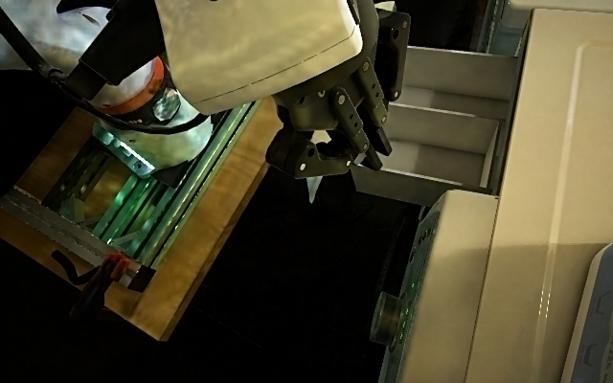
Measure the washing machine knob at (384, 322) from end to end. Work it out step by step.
True size ≈ 4.8 cm
Opposite edges: (379, 343), (392, 295)
Size in pixels = √((392 - 379)² + (343 - 295)²) = 50 px
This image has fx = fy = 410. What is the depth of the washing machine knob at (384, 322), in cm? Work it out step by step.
Depth = focal length × true size / size in pixels = 410 × 4.8 / 50 = 39.4 cm
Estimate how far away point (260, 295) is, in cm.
142.3
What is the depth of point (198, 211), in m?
0.688
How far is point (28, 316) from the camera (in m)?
1.593
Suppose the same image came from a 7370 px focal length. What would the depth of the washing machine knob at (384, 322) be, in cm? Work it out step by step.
Depth = focal length × true size / size in pixels = 7370 × 4.8 / 50 = 707.5 cm
